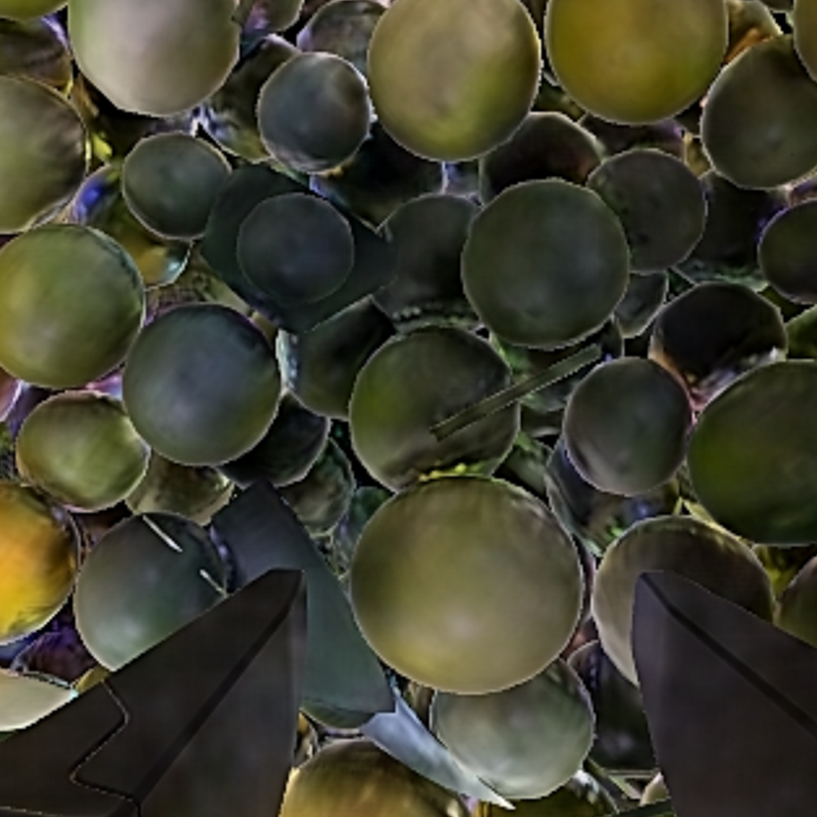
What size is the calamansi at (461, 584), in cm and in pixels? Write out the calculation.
Real span ≈ 2.7 cm
Edge pixels: (349, 584), (582, 584)
Apparent span = 582 - 349 = 233 px
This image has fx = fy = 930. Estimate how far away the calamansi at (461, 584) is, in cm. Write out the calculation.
Depth = focal length × real span / apparent span = 930 × 2.7 / 233 = 10.8 cm
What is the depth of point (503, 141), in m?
0.126
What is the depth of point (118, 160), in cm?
13.5
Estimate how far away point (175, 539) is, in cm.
11.6
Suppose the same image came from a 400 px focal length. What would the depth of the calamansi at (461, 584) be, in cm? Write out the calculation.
Depth = focal length × real span / apparent span = 400 × 2.7 / 233 = 4.6 cm
